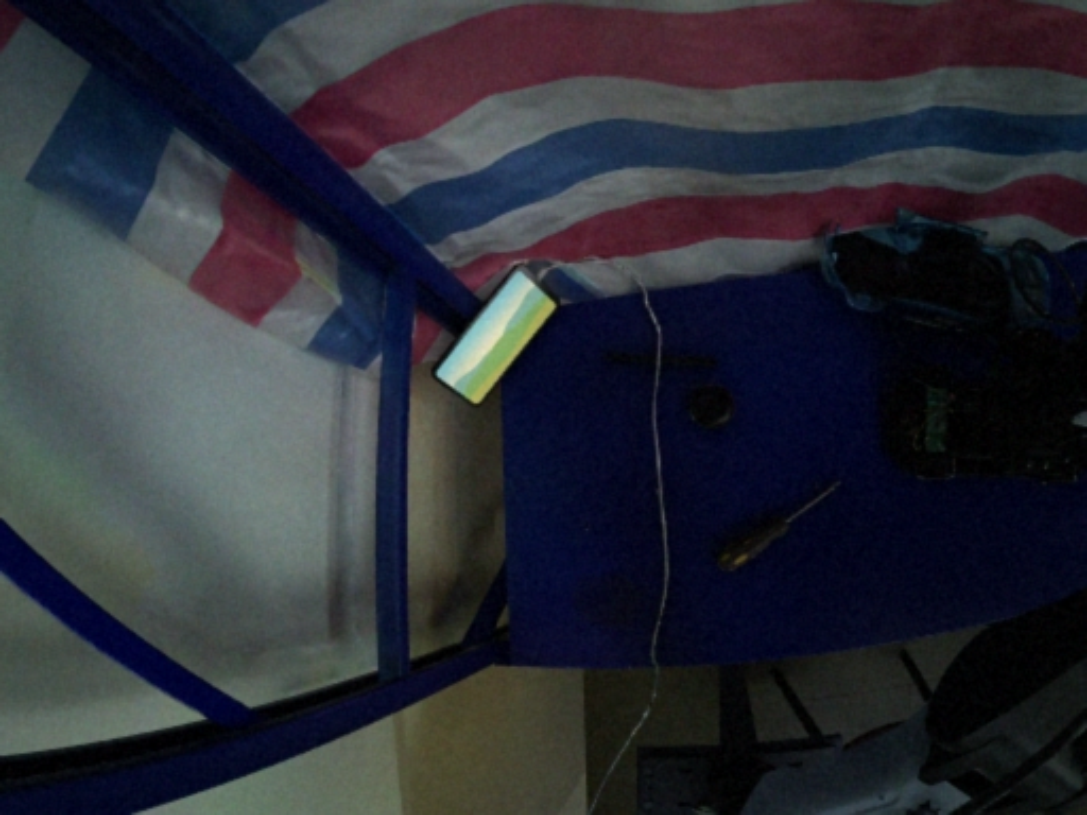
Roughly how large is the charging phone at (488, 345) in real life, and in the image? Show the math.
Real span: about 16.0 cm
Endpoints: (451, 392), (541, 280)
Span in the image = sqrt((541 - 451)^2 + (392 - 280)^2) = 144 px
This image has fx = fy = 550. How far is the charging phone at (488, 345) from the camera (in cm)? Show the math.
Distance from the camera = focal length * real span / span in the image = 550 * 16.0 / 144 = 61.1 cm
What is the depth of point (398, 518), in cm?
43.2
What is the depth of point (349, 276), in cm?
45.7
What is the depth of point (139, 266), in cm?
29.3
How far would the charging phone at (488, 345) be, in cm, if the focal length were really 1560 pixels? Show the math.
Distance from the camera = focal length * real span / span in the image = 1560 * 16.0 / 144 = 173.3 cm
